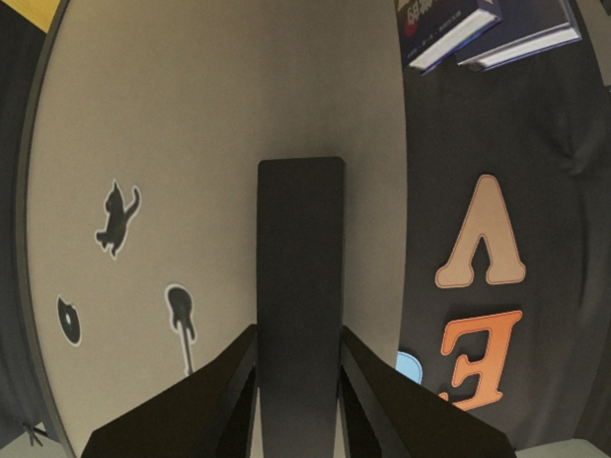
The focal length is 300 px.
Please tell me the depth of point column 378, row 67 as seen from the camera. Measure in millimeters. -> 119mm or so.
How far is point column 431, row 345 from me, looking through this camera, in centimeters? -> About 71cm from the camera.
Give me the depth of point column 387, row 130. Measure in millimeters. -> Somewhere near 119mm.
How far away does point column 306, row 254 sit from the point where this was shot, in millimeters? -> About 95mm.
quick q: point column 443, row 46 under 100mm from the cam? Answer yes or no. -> No.
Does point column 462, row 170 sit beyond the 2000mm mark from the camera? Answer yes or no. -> No.
